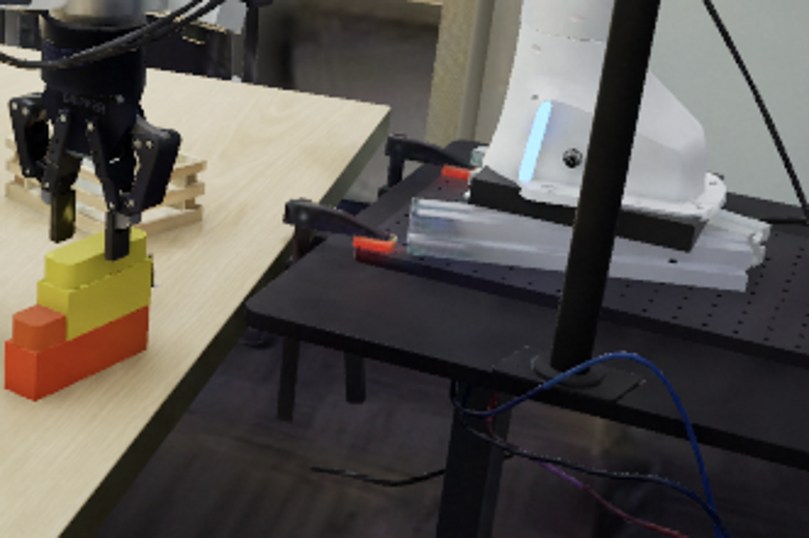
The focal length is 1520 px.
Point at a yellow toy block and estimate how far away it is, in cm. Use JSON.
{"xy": [96, 295], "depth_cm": 110.3}
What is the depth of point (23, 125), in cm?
109.1
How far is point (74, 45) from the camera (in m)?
1.01
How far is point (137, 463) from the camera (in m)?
1.07
